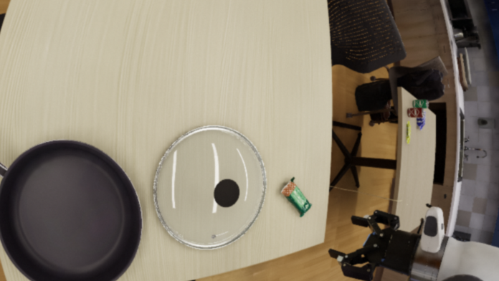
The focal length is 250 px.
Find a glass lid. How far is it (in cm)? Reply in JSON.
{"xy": [206, 171], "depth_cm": 48.7}
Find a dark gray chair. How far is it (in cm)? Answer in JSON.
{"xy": [363, 68], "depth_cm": 97.2}
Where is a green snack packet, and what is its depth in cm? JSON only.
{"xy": [296, 201], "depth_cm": 66.2}
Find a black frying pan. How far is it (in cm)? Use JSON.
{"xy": [87, 217], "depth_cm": 38.9}
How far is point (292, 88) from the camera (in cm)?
64.2
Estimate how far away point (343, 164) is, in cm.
201.6
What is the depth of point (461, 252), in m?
0.255
